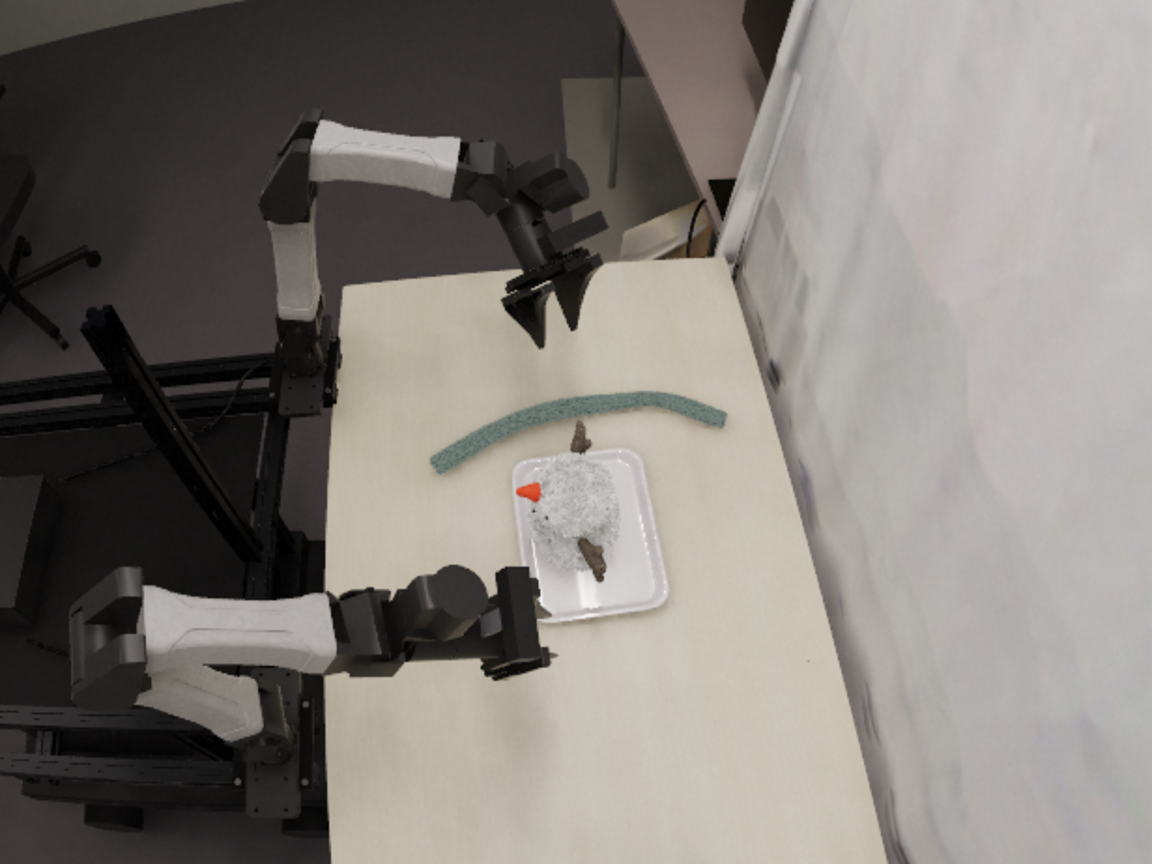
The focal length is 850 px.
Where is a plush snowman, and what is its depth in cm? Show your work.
Position in the image: (567, 483)
Edges: (546, 463), (606, 568)
Size in pixels = √((606 - 546)² + (568 - 463)²) = 121 px
Real size ≈ 15.3 cm
Depth = focal length · real size / size in pixels = 850 · 15.3 / 121 = 107.5 cm
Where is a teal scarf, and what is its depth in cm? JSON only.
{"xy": [492, 434], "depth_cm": 127.7}
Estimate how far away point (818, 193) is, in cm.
113.6
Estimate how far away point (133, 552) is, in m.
1.135
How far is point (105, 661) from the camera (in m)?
0.598
